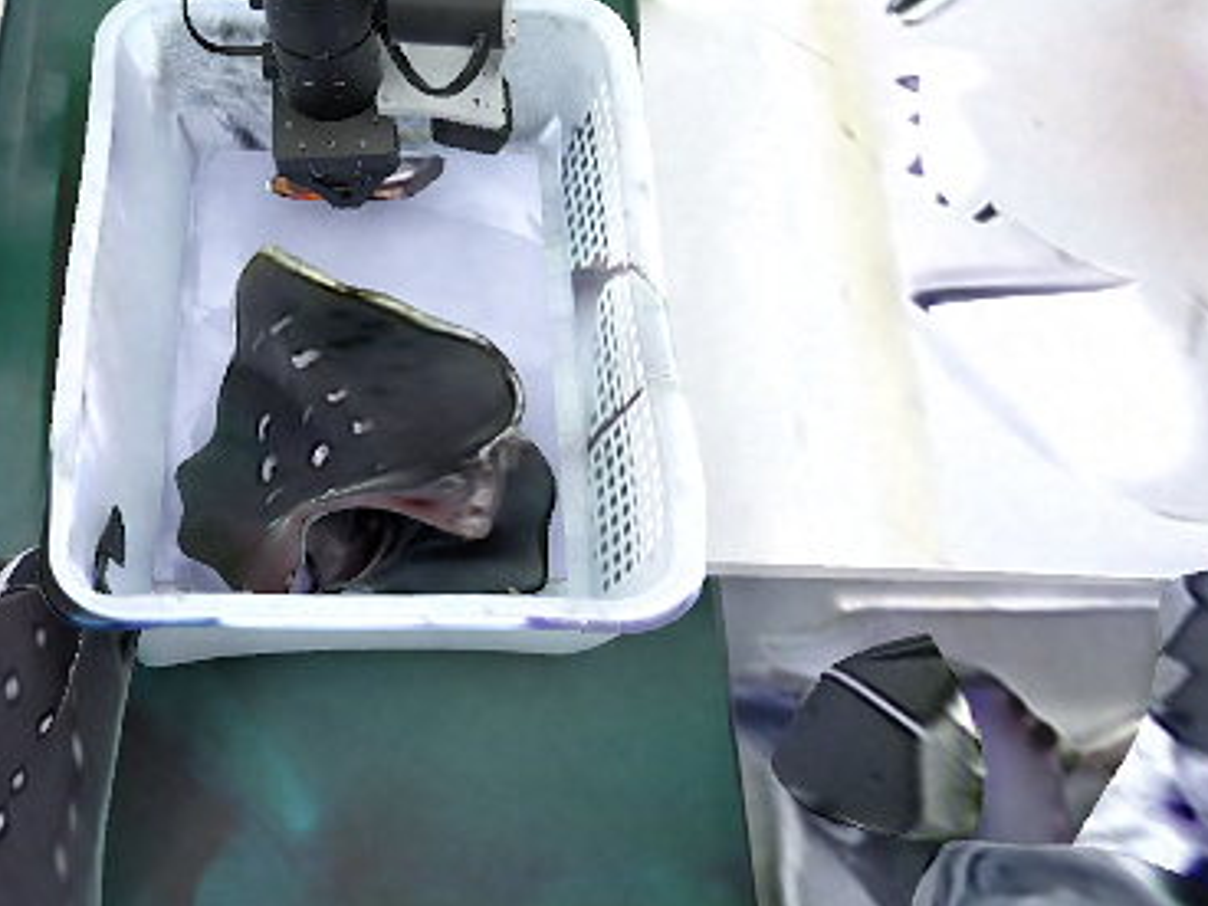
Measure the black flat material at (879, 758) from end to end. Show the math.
True size ≈ 9.8 cm
Edge pixels: (840, 660), (912, 839)
Size in the image = √((912 − 840)² + (839 − 660)²) = 193 px
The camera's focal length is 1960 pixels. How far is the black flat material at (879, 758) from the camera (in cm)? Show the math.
Depth = focal length × true size / size in the image = 1960 × 9.8 / 193 = 99.5 cm
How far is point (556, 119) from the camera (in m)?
1.171
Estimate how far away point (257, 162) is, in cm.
116.8
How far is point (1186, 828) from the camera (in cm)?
94.4
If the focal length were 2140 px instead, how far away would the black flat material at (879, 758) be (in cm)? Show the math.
Depth = focal length × true size / size in the image = 2140 × 9.8 / 193 = 108.7 cm
